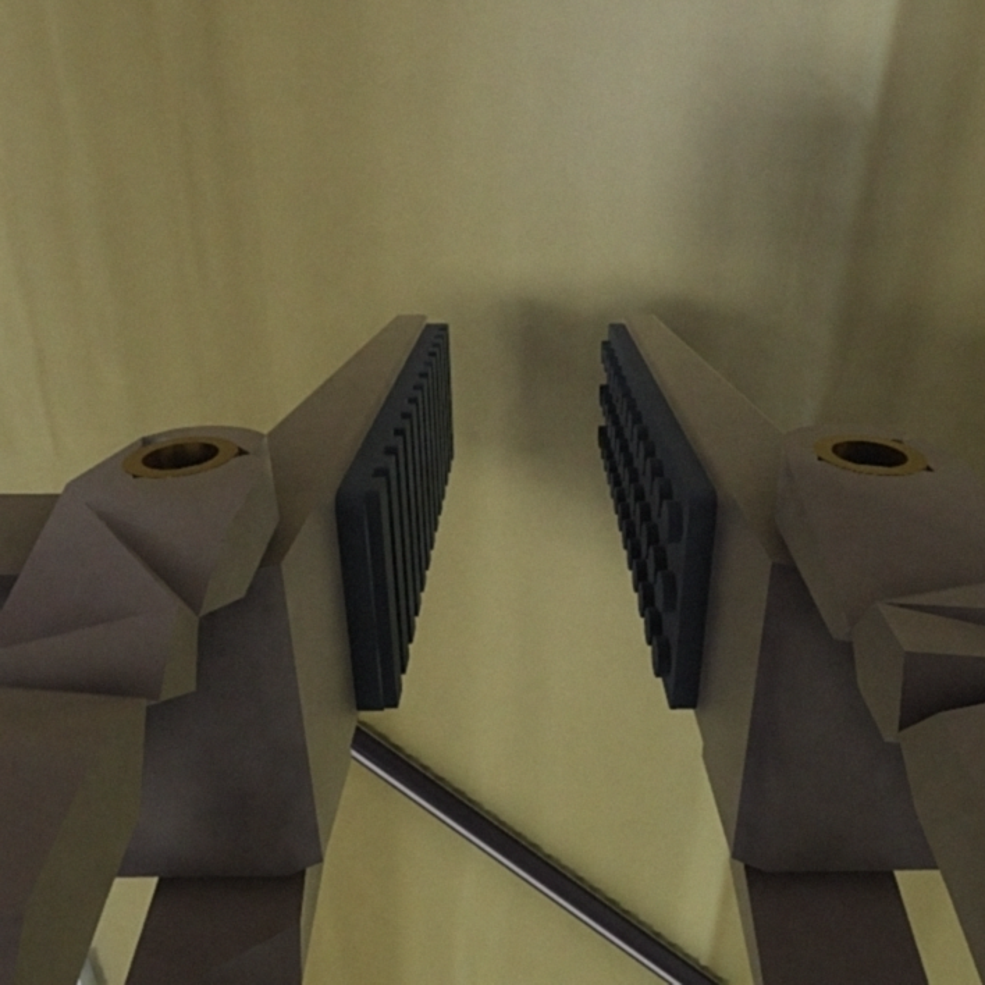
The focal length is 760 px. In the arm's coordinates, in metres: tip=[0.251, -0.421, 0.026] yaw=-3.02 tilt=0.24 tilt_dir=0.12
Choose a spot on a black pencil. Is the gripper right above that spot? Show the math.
Black pencil: at (484, 828)
Spot straight below the gripper: (578, 326)
Offset right in the picture ~ -0.020 m
Offset up in the picture ~ -0.126 m
Picture right, in the arm's axes = (cos(yaw), sin(yaw)) = (cos(-3.02), sin(-3.02)) = (-0.993, -0.121)
Picture up, in the arm's axes = (-sin(yaw), cos(yaw)) = (0.121, -0.993)
Move = offset right * picture right + offset up * picture up = -0.020 * (-0.993, -0.121) + (-0.126) * (0.121, -0.993) = (0.005, 0.128) m
New position = tip + move = (0.251, -0.421) + (0.005, 0.128) = (0.256, -0.293) m
Length of the move = sqrt(0.005**2 + 0.128**2) = 0.128 m
Lined up (within 0.02 m)? 0.128 >= 0.02, so no
